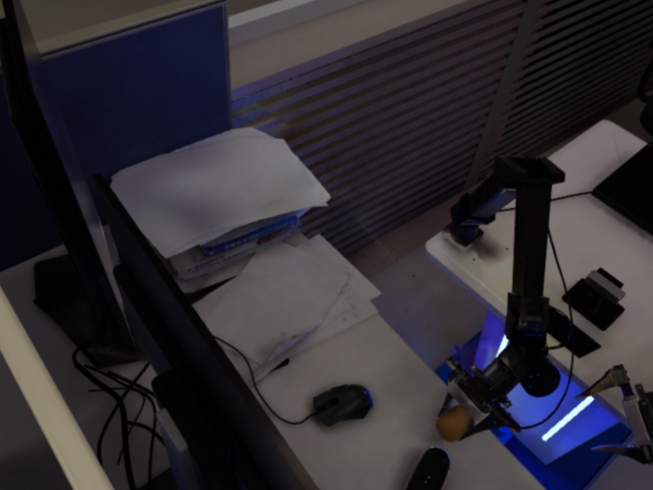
Depth-wise, the white book located at (181, 264) or the large black monitor located at (245, 451): which comes first? Return JSON. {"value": "large black monitor"}
Depth-wise, the point at (277, 243) or the point at (430, 38): which comes first? Return JSON. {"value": "point at (277, 243)"}
Depth-wise, the white paper located at (266, 304) or the point at (605, 214): which comes first? Return JSON. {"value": "white paper located at (266, 304)"}
Depth-wise, the point at (17, 19) or the papers located at (188, 211): which comes first? Return JSON. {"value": "point at (17, 19)"}
Depth-wise, the point at (357, 168) or the point at (136, 37): which comes first? Return JSON. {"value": "point at (136, 37)"}
Taking depth into account, what's the distance between the point at (136, 37) and the papers located at (188, 211)? Answer in m. Return JSON. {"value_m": 0.35}
In this picture, how far from the camera is the point at (338, 185)? Answer in m. Return JSON. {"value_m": 2.05}
Taking depth into account, what's the distance between the white paper located at (266, 304) and the white book located at (181, 264)? Answer in m. Return JSON. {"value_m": 0.19}
